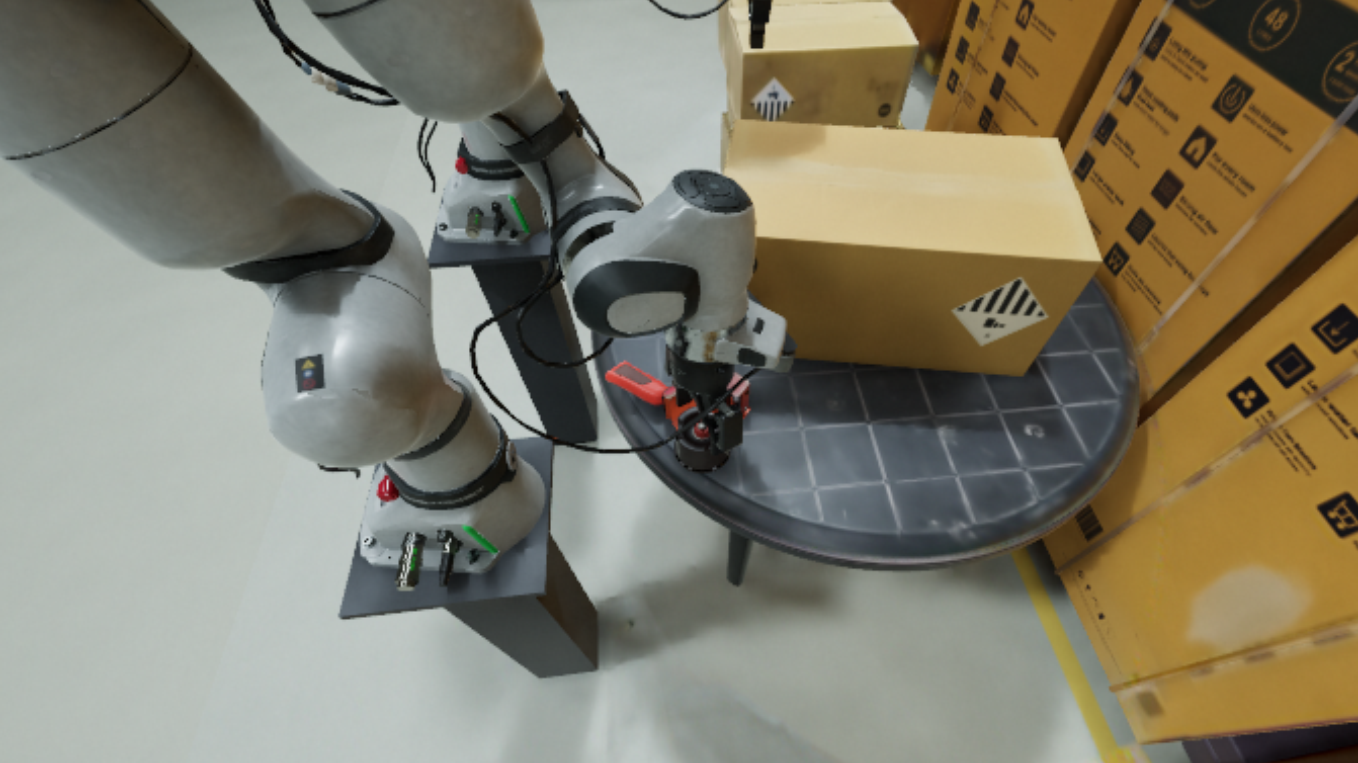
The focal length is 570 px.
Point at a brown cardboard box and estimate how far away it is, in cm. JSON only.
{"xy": [1006, 227], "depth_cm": 74.6}
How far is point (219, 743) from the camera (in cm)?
120.2
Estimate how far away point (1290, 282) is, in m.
0.776
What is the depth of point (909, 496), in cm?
78.1
